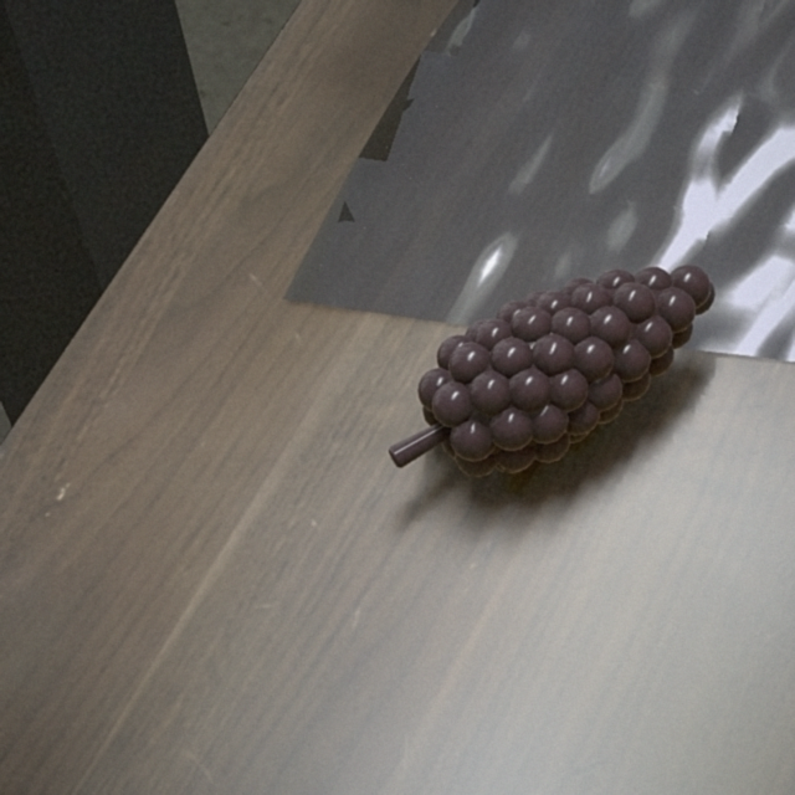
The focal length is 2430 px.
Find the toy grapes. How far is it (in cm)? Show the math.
Position in the image: (608, 352)
Edges: (393, 461), (709, 279)
Apparent span = sqrt((709 - 393)^2 + (461 - 279)^2) = 365 px
Real span: about 14.4 cm
Distance = focal length * real span / apparent span = 2430 * 14.4 / 365 = 95.9 cm
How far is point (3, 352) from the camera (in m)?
1.72
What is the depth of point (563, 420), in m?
0.93
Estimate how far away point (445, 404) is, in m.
0.93
